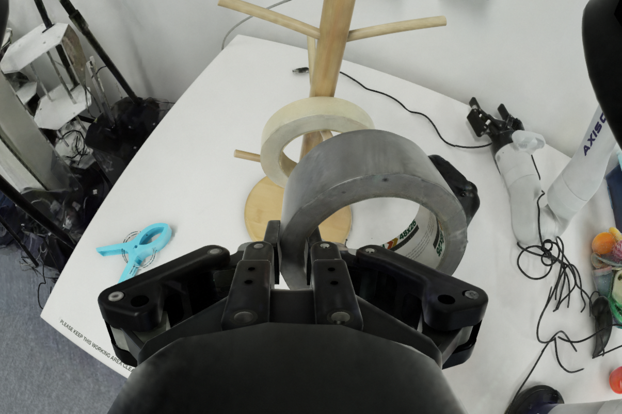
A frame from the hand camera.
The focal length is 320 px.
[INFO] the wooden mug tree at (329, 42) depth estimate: 8.5 inches
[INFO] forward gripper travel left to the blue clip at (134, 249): 8.5 inches
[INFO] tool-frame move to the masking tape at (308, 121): right: 0.6 inches, up: 2.5 inches, forward: 3.8 inches
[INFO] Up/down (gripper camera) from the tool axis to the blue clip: down
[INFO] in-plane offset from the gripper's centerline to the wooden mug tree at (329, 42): right: 1.1 inches, up: 4.9 inches
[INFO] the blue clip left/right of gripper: left
